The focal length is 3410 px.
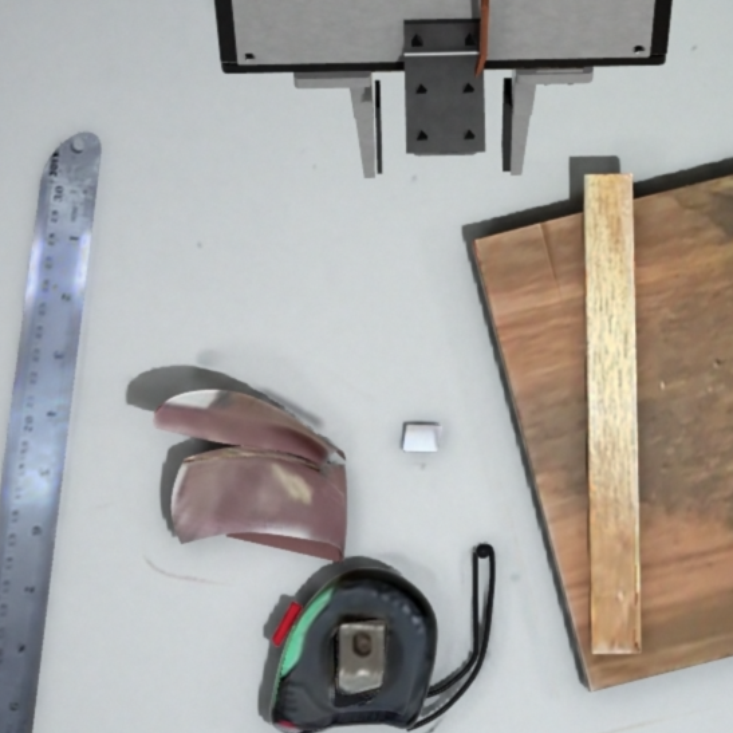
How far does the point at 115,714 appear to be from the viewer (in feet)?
4.719

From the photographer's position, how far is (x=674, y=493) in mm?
1418

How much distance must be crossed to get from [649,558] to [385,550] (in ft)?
0.370

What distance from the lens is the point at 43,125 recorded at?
1.461 m

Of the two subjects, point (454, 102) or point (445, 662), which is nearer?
point (454, 102)

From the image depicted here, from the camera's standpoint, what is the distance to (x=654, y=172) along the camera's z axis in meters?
1.454

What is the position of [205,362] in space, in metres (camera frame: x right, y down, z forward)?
(-0.068, -0.002, 1.451)

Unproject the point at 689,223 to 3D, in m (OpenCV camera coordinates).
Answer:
(0.135, -0.060, 1.427)

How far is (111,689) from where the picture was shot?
1.439 metres

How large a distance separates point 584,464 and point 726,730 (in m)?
0.128

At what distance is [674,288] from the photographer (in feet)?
4.675

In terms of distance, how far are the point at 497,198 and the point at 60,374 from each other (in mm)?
201

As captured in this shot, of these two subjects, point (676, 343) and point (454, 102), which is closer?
point (454, 102)

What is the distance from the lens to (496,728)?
4.707 ft

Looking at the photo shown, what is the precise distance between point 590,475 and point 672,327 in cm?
7.1

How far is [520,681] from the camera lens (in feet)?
4.712
